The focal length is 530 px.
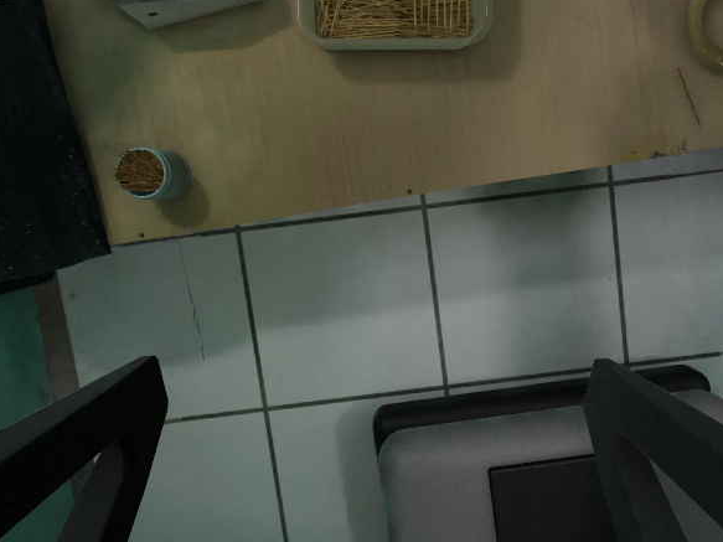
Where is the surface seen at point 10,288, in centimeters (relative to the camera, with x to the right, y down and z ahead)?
(-49.3, 2.3, 78.1)

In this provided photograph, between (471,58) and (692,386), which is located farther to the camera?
(692,386)

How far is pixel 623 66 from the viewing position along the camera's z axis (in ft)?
1.646

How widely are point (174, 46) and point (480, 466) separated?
23.22 inches

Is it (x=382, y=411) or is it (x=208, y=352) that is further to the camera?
(x=208, y=352)

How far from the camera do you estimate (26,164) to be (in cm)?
52.2

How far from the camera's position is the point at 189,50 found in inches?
20.51

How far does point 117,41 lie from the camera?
20.60 inches

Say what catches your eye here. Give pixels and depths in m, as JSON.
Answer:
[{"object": "clear tape roll", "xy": [701, 45], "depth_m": 0.480}]

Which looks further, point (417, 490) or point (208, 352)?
point (208, 352)

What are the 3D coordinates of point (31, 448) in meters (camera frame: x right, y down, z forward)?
(-0.044, 0.024, 0.075)

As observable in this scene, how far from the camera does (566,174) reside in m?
0.796

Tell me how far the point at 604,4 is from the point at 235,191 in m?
0.409

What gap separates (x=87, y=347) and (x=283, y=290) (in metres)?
0.324

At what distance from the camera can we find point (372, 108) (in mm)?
520

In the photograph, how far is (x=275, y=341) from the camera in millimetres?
857

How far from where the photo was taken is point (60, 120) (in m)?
0.518

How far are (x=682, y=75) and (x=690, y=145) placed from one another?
0.070 metres
